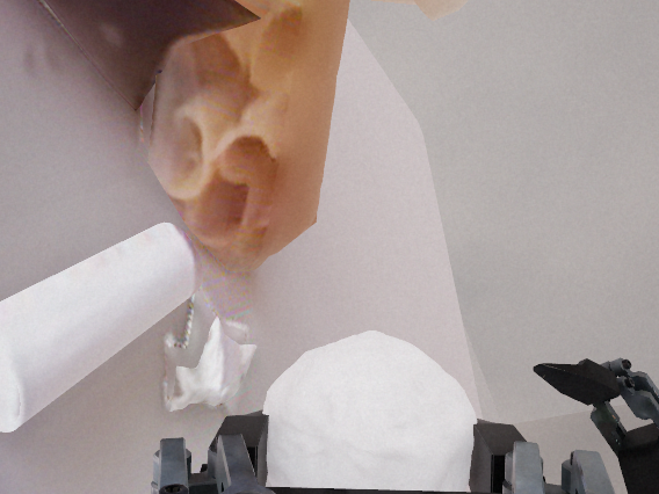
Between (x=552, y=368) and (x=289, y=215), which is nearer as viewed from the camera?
(x=552, y=368)

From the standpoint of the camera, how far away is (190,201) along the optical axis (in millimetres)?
375

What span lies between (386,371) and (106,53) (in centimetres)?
24.1

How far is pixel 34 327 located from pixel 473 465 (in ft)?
0.515

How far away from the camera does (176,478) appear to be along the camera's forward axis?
4.97 inches

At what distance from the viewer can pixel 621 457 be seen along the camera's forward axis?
35.2 centimetres

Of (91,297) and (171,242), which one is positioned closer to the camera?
(91,297)

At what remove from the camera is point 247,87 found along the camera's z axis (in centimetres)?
38.7

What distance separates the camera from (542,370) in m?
0.325

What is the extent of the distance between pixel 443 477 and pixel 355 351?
43mm

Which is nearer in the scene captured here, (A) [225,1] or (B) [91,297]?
(B) [91,297]

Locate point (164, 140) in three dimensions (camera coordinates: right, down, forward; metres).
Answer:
(-0.090, -0.058, 0.349)

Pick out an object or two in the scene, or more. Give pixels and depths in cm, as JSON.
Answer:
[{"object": "crumpled white tissue", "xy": [222, 367], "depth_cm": 35.4}, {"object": "white paper roll", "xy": [26, 339], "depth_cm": 22.5}]

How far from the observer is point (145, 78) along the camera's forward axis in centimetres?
34.5

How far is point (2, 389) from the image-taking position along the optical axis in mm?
229

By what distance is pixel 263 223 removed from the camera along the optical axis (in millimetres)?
427

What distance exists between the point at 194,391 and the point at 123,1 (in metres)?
0.197

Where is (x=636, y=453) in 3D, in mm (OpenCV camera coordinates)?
(165, 111, 346)
